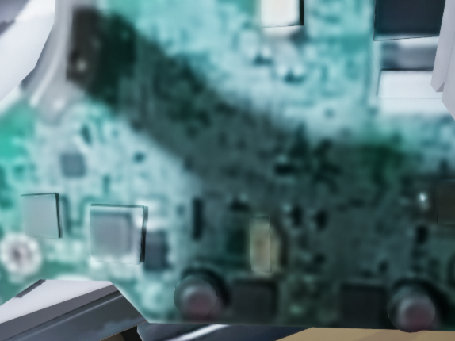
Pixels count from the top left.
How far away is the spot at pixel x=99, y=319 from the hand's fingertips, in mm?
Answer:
113 mm.
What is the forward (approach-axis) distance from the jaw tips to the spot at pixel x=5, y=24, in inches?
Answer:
1.4 in along the approach axis.
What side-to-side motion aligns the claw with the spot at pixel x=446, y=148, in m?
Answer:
Should be 0.037 m right.
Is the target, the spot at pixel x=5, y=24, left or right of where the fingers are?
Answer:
left
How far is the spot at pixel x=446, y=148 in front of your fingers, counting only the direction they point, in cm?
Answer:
Around 1.2 cm forward.
